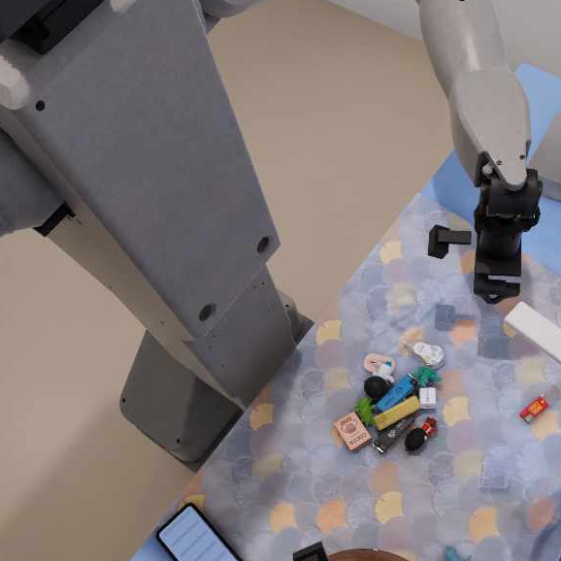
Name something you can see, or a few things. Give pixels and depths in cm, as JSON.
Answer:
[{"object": "mobile telephone", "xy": [201, 557], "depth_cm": 96.0}]

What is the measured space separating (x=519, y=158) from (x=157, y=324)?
558 millimetres

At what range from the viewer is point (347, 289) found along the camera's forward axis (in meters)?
1.15

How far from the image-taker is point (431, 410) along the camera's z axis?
3.322 ft

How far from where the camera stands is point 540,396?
976mm

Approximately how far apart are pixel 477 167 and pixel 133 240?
0.45 m

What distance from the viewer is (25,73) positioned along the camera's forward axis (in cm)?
50.2

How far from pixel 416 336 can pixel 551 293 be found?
250 mm

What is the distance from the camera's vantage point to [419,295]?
1.12 m

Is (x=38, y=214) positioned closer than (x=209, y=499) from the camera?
Yes

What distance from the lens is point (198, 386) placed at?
146.3cm

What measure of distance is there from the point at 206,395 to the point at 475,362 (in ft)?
2.26

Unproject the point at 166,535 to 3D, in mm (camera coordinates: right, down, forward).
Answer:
(-183, 408, 989)

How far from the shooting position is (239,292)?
34.19 inches

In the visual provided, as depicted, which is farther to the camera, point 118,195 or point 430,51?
point 430,51

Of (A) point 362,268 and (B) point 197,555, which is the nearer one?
(B) point 197,555

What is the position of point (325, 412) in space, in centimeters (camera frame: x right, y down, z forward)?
(7.6, 22.4, 104.7)

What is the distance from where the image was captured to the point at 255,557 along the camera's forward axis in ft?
3.13
